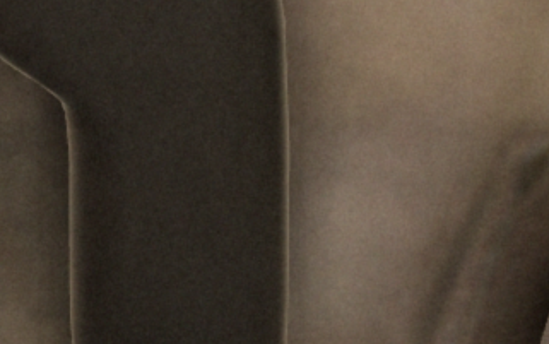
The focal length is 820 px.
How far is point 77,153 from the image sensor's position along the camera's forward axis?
0.091 metres

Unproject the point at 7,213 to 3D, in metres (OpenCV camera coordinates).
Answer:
(-0.037, 0.006, 0.110)

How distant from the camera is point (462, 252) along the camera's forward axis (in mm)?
136

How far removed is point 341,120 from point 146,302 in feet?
0.134

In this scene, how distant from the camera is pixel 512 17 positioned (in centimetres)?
12.1

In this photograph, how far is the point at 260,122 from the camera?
0.300 feet

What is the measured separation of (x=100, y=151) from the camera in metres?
0.088

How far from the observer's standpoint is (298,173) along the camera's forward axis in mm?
121

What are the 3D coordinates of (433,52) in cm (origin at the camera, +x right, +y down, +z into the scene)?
(2.2, -1.7, 12.0)

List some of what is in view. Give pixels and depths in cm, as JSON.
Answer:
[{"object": "black handled knife", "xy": [192, 319], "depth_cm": 9.9}]

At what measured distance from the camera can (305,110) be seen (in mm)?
117

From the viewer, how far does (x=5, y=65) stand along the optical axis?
0.102m

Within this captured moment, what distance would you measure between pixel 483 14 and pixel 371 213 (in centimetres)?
3.3

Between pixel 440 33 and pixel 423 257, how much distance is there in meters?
0.037
